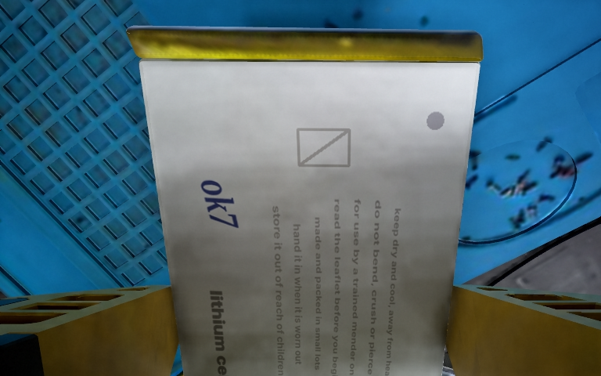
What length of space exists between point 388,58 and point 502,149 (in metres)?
0.064

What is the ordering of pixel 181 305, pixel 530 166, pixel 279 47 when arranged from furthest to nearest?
pixel 530 166
pixel 181 305
pixel 279 47

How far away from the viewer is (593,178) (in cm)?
14.2

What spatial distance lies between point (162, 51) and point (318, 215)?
0.148 feet

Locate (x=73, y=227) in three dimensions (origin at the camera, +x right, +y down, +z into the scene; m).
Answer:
(-0.073, 0.013, 0.165)

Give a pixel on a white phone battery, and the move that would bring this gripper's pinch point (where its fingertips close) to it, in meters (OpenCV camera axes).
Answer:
[269, 153], offset (-0.009, -0.037, -0.023)

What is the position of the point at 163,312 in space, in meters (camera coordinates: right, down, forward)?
(-0.030, 0.027, 0.113)

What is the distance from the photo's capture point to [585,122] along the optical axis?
135mm

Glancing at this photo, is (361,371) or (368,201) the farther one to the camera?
(361,371)

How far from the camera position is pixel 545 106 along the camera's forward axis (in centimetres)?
13.5

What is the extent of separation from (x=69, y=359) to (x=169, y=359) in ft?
0.162

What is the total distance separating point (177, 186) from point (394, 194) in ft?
0.148

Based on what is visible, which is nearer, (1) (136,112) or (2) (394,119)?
(2) (394,119)

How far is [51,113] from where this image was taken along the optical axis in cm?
14.9

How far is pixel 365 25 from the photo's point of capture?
13.2cm

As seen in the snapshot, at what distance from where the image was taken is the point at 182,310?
0.396 feet

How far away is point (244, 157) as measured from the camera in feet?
0.336

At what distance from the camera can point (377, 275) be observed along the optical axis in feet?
0.378
